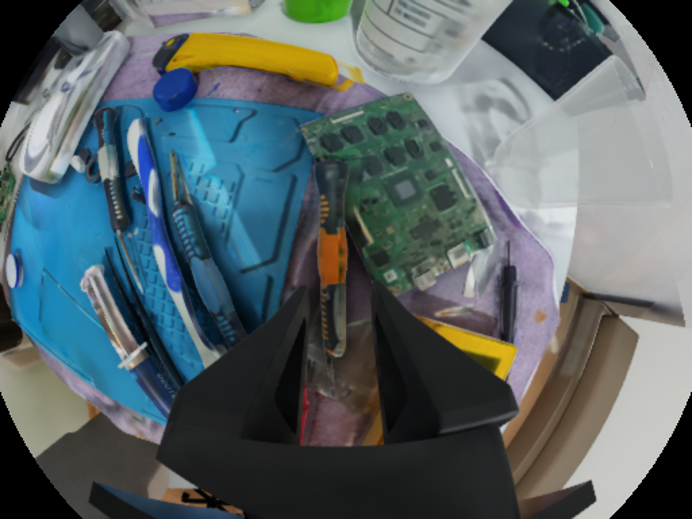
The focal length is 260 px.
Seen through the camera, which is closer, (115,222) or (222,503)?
(115,222)

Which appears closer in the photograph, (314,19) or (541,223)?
(314,19)

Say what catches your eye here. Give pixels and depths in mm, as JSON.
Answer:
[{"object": "syringe", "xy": [111, 318], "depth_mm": 106}, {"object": "yellow utility knife", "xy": [308, 65], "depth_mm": 122}, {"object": "clear drinking cup", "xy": [612, 158], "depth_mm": 61}, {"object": "dark green circuit board", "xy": [403, 230], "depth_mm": 138}]

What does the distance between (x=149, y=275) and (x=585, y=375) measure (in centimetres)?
182.9

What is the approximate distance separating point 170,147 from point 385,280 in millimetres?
156

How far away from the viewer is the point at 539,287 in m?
0.161

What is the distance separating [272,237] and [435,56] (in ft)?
0.478

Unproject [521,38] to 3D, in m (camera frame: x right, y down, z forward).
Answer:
(0.161, -0.203, 0.130)

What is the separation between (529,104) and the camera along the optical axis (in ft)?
0.544

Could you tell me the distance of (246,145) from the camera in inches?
5.16

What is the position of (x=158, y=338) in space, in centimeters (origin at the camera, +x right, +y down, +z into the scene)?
(-11.6, 4.9, 12.3)

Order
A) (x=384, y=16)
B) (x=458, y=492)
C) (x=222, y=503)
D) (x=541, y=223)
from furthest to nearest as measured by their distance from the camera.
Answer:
(x=222, y=503), (x=541, y=223), (x=384, y=16), (x=458, y=492)

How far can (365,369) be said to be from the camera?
14.4 cm

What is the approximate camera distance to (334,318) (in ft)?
0.412

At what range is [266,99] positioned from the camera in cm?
13.3

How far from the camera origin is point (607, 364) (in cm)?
79.6

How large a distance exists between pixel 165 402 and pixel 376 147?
195 millimetres

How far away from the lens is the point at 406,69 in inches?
5.10
